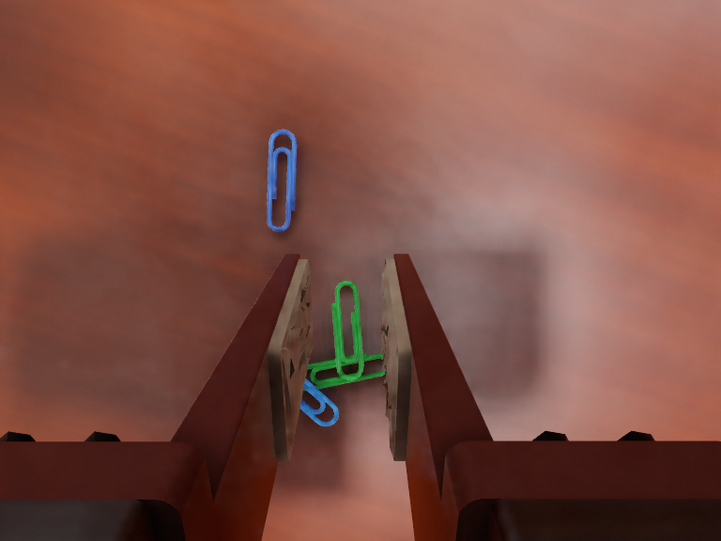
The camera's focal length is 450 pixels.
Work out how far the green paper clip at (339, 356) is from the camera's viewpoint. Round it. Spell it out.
thirteen centimetres
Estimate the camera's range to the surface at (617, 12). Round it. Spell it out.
twelve centimetres
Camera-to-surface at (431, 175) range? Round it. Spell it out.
thirteen centimetres
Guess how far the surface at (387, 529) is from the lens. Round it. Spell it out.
fourteen centimetres
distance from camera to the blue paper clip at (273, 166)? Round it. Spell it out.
thirteen centimetres
